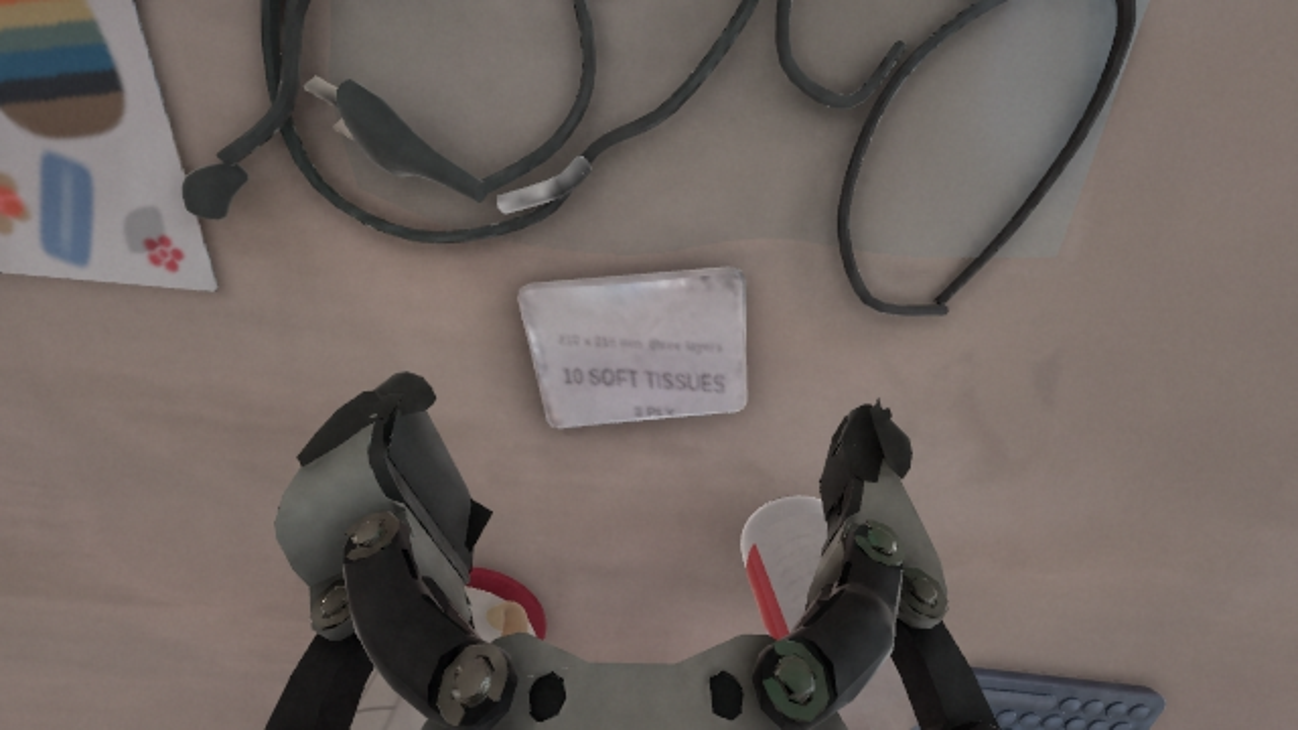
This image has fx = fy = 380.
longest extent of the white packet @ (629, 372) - 4 inches
